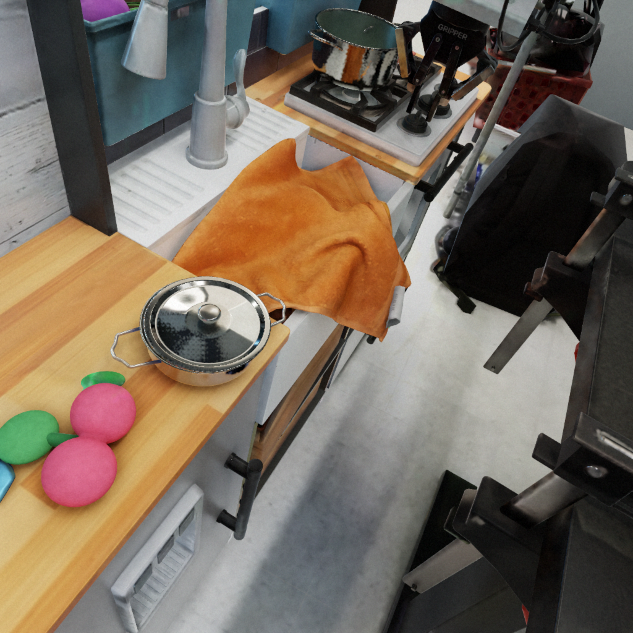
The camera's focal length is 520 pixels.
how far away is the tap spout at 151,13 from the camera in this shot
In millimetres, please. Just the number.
423
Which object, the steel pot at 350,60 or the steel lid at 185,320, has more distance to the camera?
steel pot
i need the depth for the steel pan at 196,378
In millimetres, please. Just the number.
391
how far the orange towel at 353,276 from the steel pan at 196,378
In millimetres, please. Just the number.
242
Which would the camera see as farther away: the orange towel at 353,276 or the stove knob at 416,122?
stove knob
